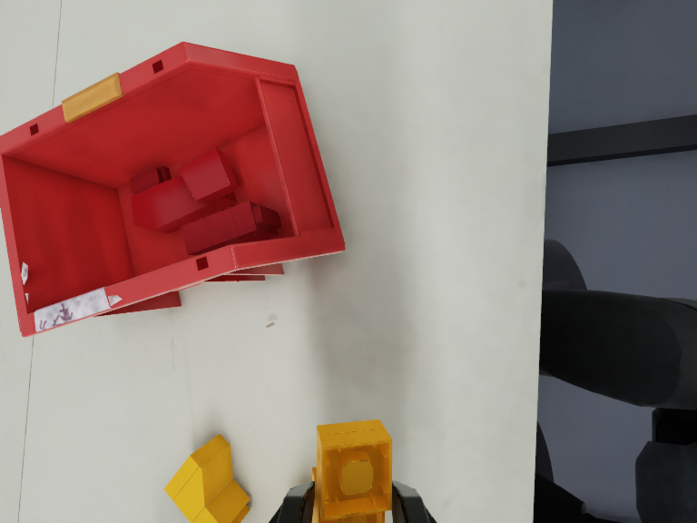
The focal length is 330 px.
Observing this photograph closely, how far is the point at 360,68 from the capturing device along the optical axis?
222mm

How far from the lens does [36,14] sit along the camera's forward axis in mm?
298

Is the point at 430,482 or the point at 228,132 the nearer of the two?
the point at 430,482

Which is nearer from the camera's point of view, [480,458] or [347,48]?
[480,458]

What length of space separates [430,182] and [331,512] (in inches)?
7.05

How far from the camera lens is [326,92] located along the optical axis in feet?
0.75

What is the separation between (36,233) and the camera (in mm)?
199

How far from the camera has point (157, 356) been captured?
0.25 meters

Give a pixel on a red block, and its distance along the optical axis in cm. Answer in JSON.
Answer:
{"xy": [189, 203], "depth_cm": 22.6}

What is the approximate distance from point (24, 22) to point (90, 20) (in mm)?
79

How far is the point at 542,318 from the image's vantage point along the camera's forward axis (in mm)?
336

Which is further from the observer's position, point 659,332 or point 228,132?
point 659,332

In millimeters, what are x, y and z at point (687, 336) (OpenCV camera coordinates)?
(254, 56, 244)

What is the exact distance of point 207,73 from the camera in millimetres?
176

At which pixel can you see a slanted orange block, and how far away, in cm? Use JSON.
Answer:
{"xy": [193, 482], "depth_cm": 20.3}

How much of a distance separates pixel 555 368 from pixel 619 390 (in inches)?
2.10

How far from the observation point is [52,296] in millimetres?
197

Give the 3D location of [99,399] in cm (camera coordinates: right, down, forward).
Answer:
(-20.1, 11.1, 26.2)

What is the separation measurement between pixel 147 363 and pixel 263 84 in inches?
8.67
